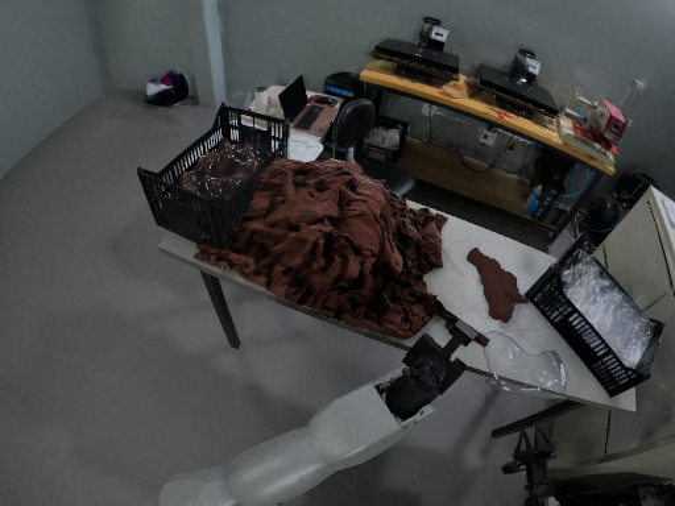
checking depth order, the black chair located at [363, 112] or the heaped brown garment located at [363, 185] nearer the camera?
Answer:
heaped brown garment
How far is the clear plastic bag located at [534, 368] from the brown cloth located at [493, 280]? Report lengths in centimeters. No need to be exact.
Answer:
30
Where along the depth axis is the brown cloth located at [493, 280], counting from the camera? Report lengths in centimeters. No need to be exact.
Answer:
97
Any idea how far the heaped brown garment located at [363, 185] is from the spot at [624, 421]? Report lengths in centimeters. No need to be exact.
Answer:
152
Which one's further back, the clear plastic bag located at [534, 368] or the spot at [214, 426]?
Answer:
spot at [214, 426]
Compute the norm of the vector from the black chair located at [363, 112] to the black crate located at [187, 220]. Report lengths in centimeters. No need to be exact.
Answer:
142
